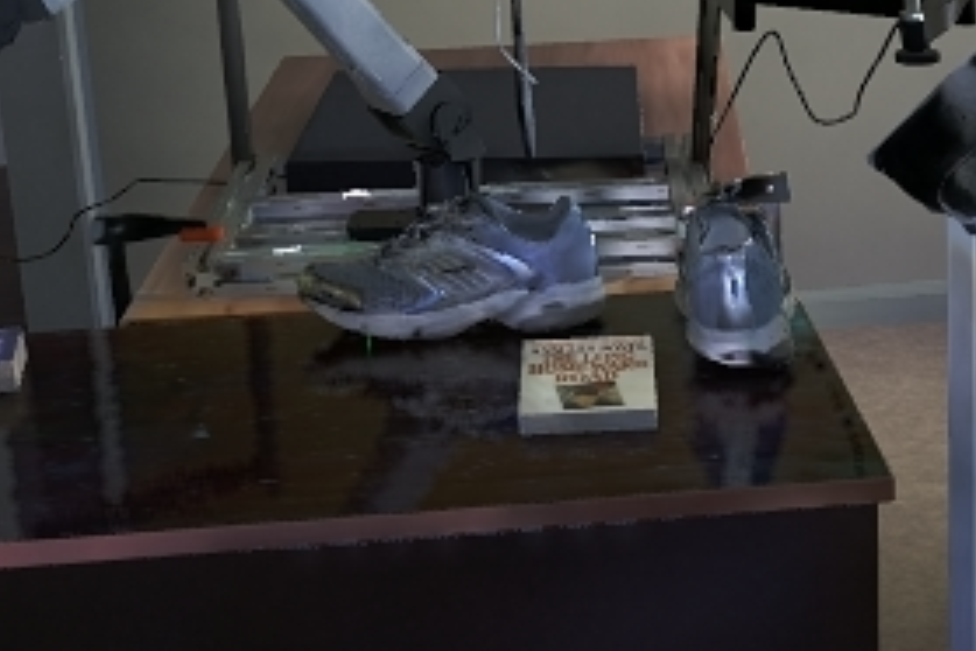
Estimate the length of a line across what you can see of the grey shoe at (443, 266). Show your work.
True span ≈ 25.8 cm
Edges: (301, 276), (598, 257)
Span in the image = √((598 − 301)² + (276 − 257)²) = 298 px
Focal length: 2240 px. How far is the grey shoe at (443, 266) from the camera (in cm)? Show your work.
Distance from the camera = focal length × true span ÷ span in the image = 2240 × 25.8 ÷ 298 = 193.9 cm
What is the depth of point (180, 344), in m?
1.95
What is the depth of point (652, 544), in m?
1.60
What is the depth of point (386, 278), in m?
1.93
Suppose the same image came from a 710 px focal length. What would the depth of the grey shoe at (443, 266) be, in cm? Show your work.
Distance from the camera = focal length × true span ÷ span in the image = 710 × 25.8 ÷ 298 = 61.5 cm
